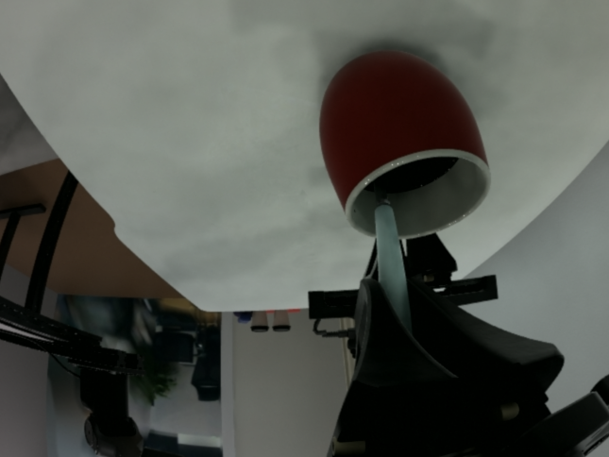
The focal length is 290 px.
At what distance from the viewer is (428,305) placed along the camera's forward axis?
8.9cm

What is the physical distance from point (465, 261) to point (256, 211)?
0.394m

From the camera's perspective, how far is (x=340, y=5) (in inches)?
4.69

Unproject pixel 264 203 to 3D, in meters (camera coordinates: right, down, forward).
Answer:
(-0.039, -0.024, 0.277)

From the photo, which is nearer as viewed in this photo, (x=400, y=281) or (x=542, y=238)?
(x=400, y=281)

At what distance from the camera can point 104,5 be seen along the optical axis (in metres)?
0.094

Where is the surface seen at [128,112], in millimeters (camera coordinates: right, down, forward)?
(-121, -82, 163)

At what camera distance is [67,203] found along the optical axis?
0.532 metres

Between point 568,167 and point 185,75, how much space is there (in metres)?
0.399

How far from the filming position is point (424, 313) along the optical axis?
3.59 inches

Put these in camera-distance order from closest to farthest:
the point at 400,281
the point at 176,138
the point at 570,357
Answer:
the point at 400,281
the point at 176,138
the point at 570,357

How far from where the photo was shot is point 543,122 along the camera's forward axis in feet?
0.602

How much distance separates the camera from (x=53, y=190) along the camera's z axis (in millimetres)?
1258

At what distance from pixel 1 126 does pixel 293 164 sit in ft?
2.671

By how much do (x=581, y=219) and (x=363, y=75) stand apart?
387 mm

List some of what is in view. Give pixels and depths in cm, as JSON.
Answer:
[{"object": "red cup", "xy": [437, 128], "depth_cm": 10.2}]

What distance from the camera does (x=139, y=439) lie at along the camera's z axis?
34.3cm

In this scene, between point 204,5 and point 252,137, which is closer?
point 204,5
